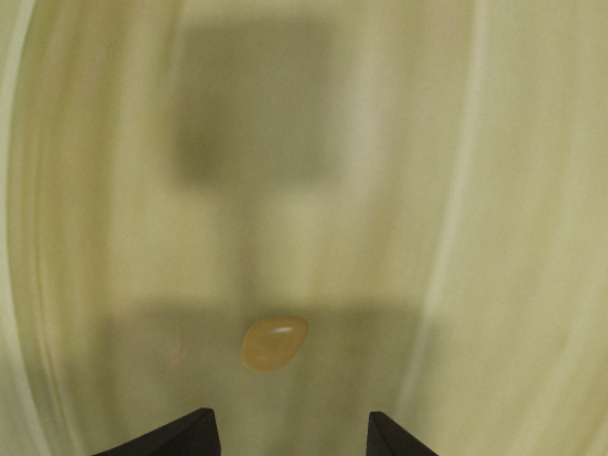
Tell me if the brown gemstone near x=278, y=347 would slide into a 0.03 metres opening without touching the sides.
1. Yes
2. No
1
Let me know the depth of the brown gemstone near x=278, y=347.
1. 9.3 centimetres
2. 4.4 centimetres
1
